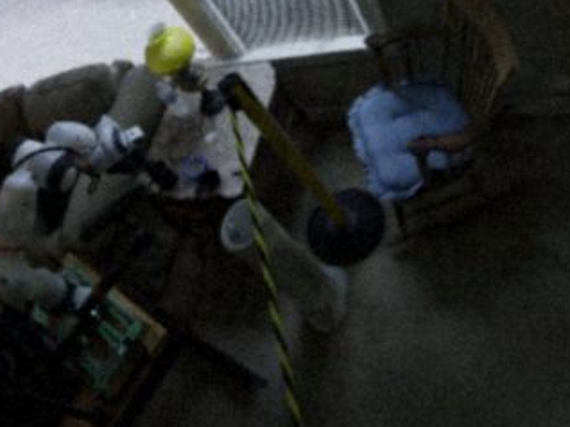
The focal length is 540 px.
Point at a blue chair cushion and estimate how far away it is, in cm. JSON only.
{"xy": [434, 108], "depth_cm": 185.6}
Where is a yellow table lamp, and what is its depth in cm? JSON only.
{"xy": [174, 42], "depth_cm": 187.3}
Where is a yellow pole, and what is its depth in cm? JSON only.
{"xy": [343, 221], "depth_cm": 220.5}
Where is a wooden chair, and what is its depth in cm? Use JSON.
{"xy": [479, 8], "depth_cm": 147.1}
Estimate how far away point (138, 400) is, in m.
2.033
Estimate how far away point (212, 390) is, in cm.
220.1
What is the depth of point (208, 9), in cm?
213.5
